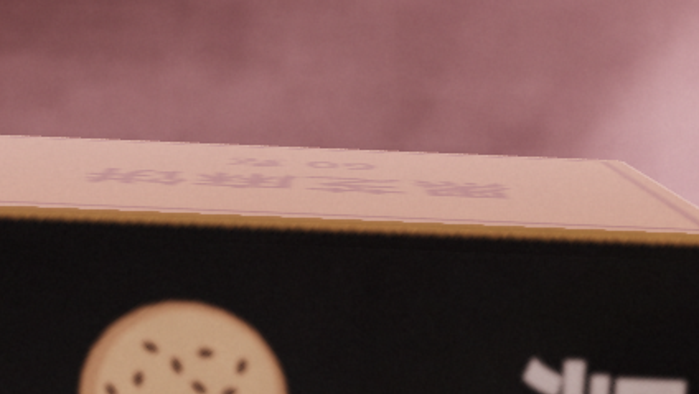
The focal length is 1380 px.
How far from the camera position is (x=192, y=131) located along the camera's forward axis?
9.92 inches

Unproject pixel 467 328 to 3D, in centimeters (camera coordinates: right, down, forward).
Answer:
(1.0, 1.1, 12.0)

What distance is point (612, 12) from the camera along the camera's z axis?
0.825 feet

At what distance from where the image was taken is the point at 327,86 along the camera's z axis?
25.2cm

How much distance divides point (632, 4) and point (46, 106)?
0.352 feet

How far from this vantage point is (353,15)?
25.0 centimetres

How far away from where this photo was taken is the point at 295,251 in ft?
0.39

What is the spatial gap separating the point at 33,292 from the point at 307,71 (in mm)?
138

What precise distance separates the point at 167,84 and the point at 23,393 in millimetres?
136

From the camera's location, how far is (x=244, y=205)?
0.409ft

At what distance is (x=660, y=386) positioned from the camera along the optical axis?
0.397 feet

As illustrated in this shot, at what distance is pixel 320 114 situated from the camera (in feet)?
0.83

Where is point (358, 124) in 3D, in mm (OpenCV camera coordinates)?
(2, -13, 253)

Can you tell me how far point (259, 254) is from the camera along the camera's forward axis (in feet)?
0.39

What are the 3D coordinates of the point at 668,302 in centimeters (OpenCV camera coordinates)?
(2.8, 0.9, 12.0)

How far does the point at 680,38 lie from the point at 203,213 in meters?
0.15
